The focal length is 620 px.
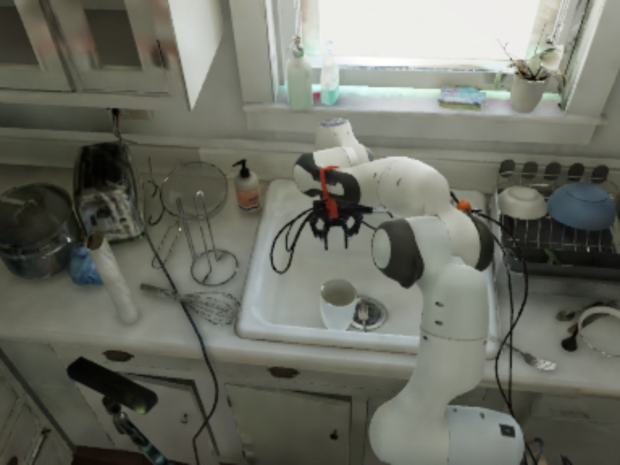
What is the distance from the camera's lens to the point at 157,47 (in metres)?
1.248

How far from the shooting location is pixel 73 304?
1.591 m

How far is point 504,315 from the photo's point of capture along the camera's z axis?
1531 millimetres

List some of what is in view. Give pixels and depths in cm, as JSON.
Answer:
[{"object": "potted plant", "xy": [522, 97], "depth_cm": 158.9}, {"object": "small soap bottle", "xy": [330, 75], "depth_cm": 162.1}, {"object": "white mug", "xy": [333, 312], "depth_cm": 162.8}]

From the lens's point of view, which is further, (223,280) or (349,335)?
(223,280)

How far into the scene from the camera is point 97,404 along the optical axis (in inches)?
74.34

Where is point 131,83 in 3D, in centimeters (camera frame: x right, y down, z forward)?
(-38.1, -31.9, 132.2)

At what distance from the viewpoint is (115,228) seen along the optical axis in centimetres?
167.5

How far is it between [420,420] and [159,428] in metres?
1.157

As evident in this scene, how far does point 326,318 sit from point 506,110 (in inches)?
28.52

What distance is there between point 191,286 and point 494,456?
88.8 cm

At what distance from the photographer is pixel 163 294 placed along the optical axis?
5.166 feet

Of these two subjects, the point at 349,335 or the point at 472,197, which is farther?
the point at 472,197

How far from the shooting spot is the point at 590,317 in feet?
4.980

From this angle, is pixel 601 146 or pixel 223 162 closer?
pixel 601 146

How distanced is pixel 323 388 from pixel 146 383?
1.597 ft

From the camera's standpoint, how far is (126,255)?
169.5 centimetres

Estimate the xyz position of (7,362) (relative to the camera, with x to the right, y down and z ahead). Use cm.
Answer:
(-85.1, 36.5, 173.5)
